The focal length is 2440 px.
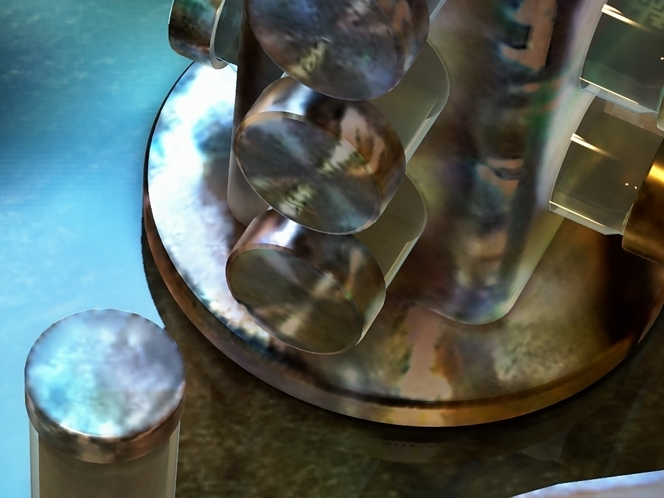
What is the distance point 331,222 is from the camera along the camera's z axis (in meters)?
0.683

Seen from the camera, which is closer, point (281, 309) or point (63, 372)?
point (63, 372)

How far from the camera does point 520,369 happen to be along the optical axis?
0.767 meters

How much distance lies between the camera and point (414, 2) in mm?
621

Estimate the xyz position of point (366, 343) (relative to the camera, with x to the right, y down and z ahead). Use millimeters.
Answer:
(11, 30, 767)

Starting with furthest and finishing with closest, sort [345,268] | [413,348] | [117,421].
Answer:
[413,348], [345,268], [117,421]

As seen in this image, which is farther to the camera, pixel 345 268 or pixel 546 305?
pixel 546 305

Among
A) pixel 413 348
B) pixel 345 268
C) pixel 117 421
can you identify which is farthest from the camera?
pixel 413 348

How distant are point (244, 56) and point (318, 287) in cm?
7.7

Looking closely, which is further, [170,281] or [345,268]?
[170,281]

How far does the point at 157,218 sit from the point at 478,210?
120 millimetres

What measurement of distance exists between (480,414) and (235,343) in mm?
80

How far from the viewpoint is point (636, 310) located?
78.6cm

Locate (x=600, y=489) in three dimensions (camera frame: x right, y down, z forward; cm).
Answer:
(5.4, 4.9, 49.5)

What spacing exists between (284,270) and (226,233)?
8.2 centimetres

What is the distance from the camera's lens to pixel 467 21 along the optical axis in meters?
0.672

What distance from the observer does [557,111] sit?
2.302 feet

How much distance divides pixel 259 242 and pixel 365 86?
0.288ft

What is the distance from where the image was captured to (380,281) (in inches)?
28.15

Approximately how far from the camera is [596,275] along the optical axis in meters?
0.791

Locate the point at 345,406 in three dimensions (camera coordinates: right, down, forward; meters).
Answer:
(0.004, 0.049, 0.762)

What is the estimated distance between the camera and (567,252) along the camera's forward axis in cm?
79.5

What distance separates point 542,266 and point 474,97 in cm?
11.2
